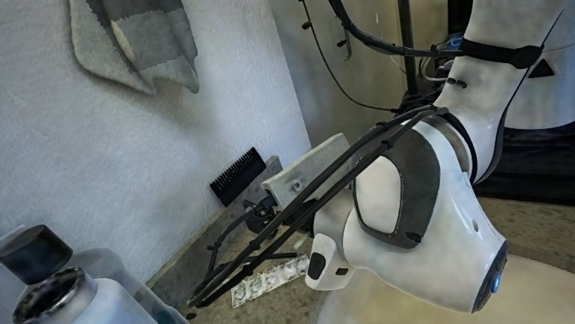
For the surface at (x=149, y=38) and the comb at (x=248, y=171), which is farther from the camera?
Comparing the comb at (x=248, y=171) and the surface at (x=149, y=38), the more distant object is the comb at (x=248, y=171).

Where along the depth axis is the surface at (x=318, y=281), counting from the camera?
The distance from the camera to the surface at (x=318, y=281) comes out to 12.5 in.

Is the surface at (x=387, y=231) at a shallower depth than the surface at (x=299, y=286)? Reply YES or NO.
YES

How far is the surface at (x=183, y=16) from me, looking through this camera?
Seen from the camera, the surface at (x=183, y=16) lies at a depth of 17.0 in.

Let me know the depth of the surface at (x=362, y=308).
Looking through the camera, the surface at (x=362, y=308) is about 18.4 in away.

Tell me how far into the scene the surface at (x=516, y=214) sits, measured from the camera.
The surface at (x=516, y=214) appears at a camera distance of 16.9 in.

